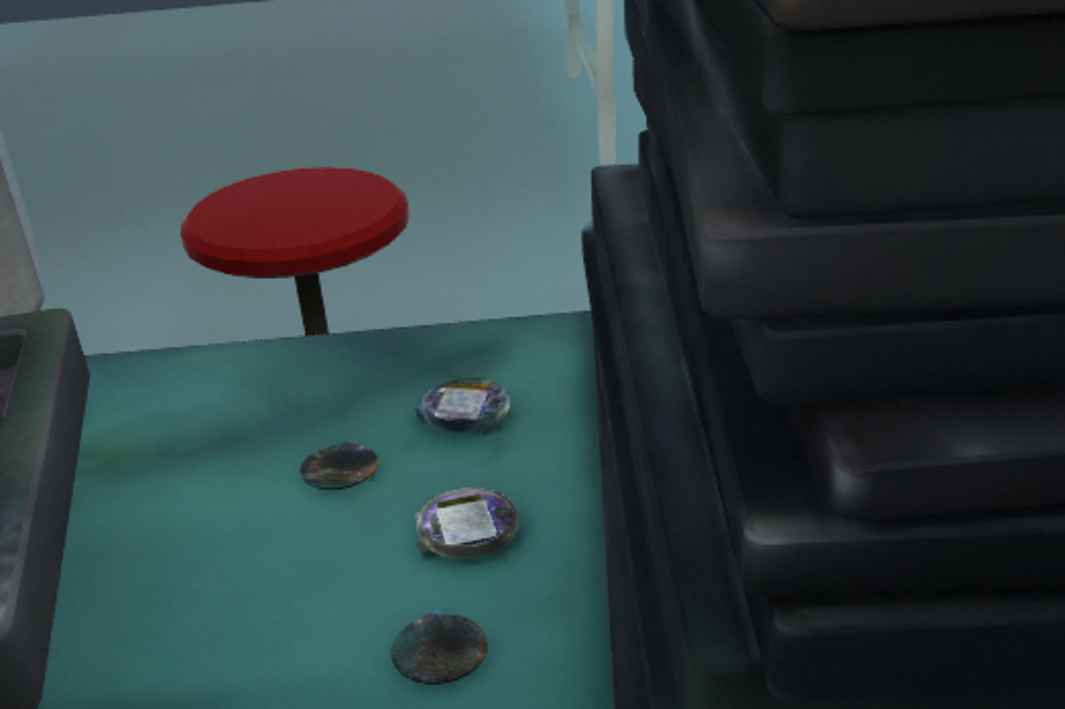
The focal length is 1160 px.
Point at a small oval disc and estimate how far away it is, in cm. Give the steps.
Pixel: (472, 508)
Edges: (417, 523), (518, 523)
Size in pixels = 518 - 417 = 101 px
True size: about 4.6 cm
Depth = focal length * true size / size in pixels = 1160 * 4.6 / 101 = 52.8 cm
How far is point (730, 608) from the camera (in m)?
0.34
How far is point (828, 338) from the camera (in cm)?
30.2
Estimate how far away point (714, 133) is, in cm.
35.7
